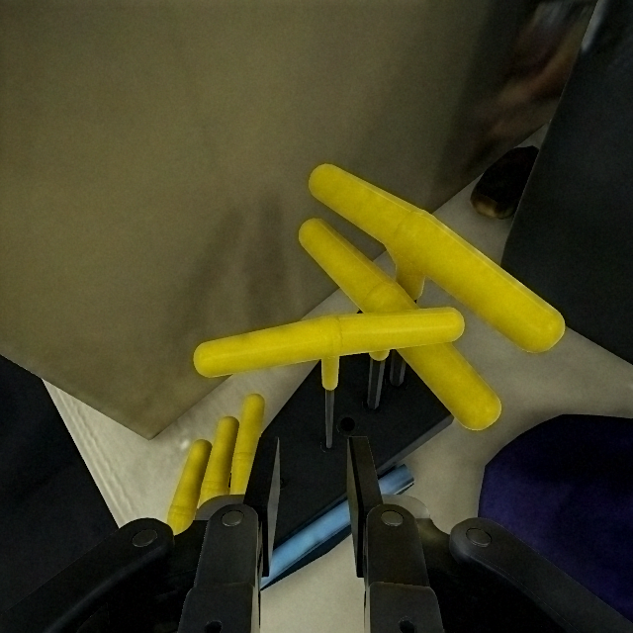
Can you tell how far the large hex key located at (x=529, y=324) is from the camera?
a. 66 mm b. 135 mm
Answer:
b. 135 mm
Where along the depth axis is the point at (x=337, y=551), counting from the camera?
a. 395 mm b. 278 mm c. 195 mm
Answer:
b. 278 mm
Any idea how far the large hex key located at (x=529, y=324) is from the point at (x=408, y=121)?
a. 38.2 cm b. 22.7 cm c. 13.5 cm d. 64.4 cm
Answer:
b. 22.7 cm
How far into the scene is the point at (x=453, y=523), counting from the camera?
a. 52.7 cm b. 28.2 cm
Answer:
b. 28.2 cm
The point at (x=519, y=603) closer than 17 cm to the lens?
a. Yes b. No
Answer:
a. Yes
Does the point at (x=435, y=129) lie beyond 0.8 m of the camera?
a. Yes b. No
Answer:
b. No
